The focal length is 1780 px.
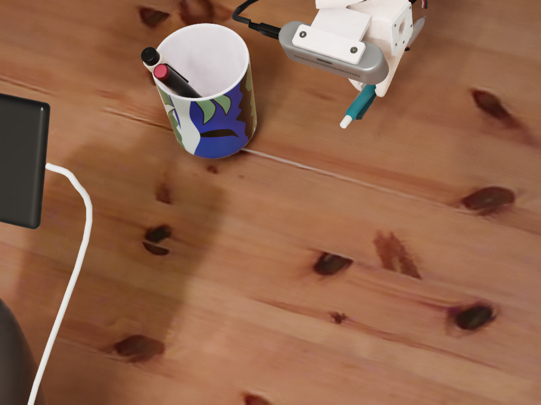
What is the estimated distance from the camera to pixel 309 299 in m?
1.447

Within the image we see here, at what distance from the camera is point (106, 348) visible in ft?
4.736

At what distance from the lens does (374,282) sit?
1.449m

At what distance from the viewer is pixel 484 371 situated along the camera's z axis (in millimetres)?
1389

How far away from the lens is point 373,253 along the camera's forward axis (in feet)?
4.808

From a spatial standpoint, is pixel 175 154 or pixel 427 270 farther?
pixel 175 154

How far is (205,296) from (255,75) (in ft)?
0.769

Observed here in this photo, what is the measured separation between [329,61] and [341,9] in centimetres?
4.6

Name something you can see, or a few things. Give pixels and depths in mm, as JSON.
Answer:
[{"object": "patterned cup", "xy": [214, 115], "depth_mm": 1474}, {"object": "black pen", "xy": [165, 76], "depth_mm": 1427}, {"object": "teal pen", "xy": [369, 98], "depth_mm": 1467}]

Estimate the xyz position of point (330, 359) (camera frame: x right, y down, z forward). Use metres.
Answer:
(0.048, 0.125, 1.412)

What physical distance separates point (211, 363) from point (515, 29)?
16.56 inches

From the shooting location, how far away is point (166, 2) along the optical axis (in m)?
1.655

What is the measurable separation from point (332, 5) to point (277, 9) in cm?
24.0

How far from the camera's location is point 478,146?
1.516 m

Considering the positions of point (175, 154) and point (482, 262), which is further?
point (175, 154)

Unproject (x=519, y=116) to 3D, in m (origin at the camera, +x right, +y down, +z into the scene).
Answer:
(0.214, -0.074, 1.529)

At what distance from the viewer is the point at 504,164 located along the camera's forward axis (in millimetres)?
1501

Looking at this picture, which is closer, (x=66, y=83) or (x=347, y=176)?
(x=347, y=176)
